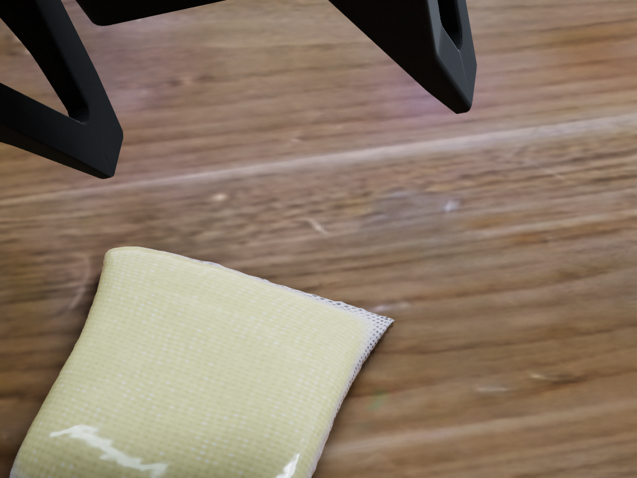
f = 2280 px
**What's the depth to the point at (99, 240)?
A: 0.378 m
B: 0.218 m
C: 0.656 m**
C

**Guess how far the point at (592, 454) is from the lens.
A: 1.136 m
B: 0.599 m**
B

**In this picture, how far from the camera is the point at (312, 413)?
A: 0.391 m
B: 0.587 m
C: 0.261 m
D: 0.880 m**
B

